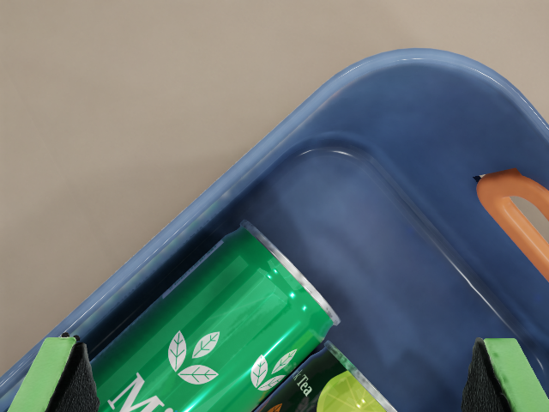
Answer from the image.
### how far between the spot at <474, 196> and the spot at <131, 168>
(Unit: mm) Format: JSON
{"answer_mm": 136}

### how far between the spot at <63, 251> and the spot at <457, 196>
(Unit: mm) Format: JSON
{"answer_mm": 159}

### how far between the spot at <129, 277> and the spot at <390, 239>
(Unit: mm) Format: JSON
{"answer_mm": 140}

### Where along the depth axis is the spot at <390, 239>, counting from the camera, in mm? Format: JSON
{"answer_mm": 241}

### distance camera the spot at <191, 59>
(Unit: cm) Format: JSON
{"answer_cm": 23.3}

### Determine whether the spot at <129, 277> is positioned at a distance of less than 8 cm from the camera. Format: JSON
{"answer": false}

